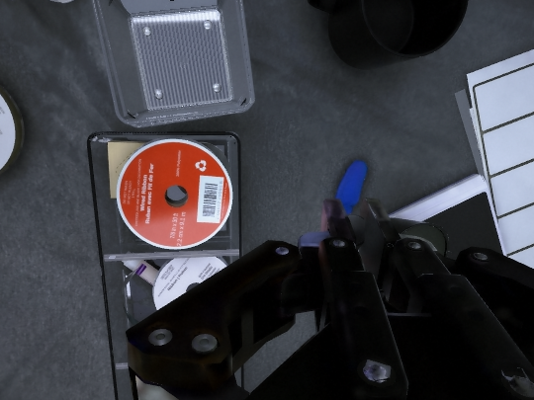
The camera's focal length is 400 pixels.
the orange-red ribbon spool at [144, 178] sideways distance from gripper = 14.3 centimeters to the left
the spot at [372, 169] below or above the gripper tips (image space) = above
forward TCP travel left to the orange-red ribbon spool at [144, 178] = 16.8 centimeters
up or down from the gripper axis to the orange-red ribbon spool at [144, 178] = down
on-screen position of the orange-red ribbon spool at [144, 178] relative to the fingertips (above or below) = above
